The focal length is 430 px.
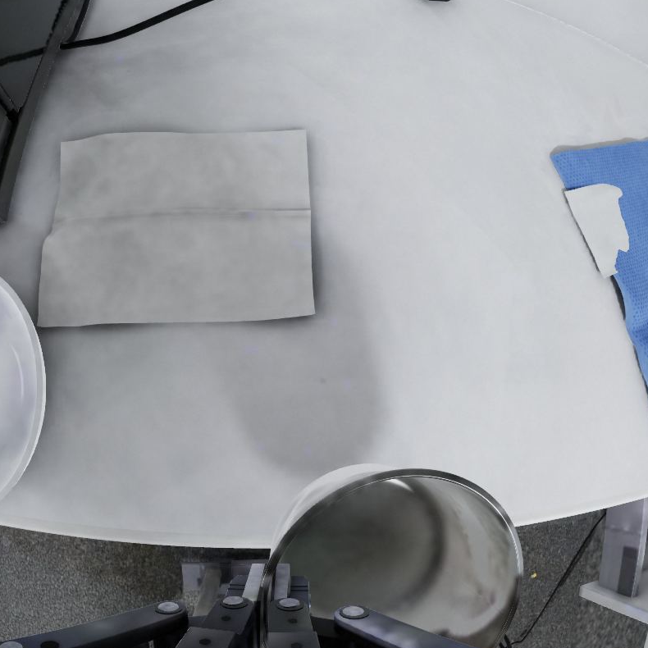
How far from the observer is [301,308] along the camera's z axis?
0.881ft

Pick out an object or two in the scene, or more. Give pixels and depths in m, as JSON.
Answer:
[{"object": "napkin", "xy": [152, 259], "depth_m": 0.265}]

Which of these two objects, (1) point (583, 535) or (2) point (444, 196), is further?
(1) point (583, 535)

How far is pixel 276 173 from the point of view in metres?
0.295

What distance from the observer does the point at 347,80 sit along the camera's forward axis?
330mm

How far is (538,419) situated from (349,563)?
0.188 metres

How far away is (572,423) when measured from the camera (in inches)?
11.74

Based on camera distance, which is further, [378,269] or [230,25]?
[230,25]

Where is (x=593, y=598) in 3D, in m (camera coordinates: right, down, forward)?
(0.415, 0.397, 0.465)

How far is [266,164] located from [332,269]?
91 mm

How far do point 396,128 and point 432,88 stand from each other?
0.224 feet

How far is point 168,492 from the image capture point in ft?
0.796

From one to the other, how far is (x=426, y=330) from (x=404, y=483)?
121mm

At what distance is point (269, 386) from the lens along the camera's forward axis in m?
0.267

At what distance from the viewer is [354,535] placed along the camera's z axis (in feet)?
0.637

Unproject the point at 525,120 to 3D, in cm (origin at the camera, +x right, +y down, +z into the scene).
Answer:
(19.6, -19.9, 35.6)

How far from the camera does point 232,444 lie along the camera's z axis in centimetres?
25.6

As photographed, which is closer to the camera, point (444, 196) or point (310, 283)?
point (310, 283)
